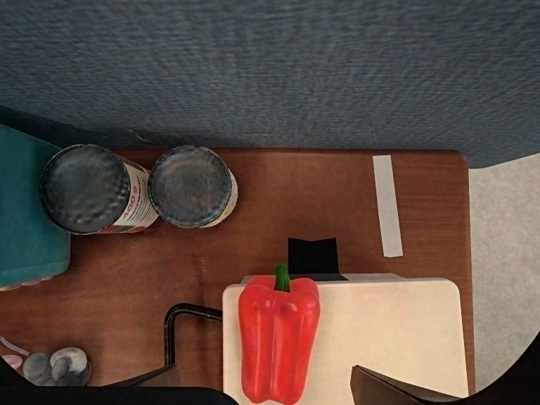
closest to lens, the drawer seen at (204, 313) or the red toy bell pepper seen at (271, 355):
the red toy bell pepper
dist the surface at (366, 372) to the red toy bell pepper seen at (271, 355):
6 cm
more distant of the surface at (470, 159) / the surface at (31, 37):
the surface at (470, 159)
true distance the surface at (74, 188) to the surface at (31, 37):
13 cm
estimated depth of the surface at (36, 16):
13 cm
the surface at (74, 188) depth (from camera):
25 cm
